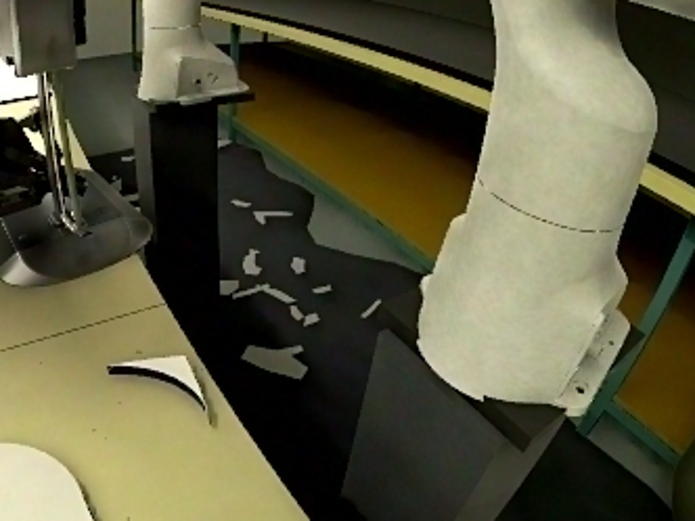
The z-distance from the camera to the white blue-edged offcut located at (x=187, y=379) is 1 ft.
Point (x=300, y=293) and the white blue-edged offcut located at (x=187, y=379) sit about 5 ft from each other.
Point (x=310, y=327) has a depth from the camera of 5 ft.
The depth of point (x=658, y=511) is 4 ft.
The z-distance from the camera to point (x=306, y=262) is 6 ft.
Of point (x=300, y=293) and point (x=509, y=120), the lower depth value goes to point (x=509, y=120).
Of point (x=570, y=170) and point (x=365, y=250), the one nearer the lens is point (x=570, y=170).
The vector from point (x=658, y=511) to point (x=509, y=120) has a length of 5 ft.
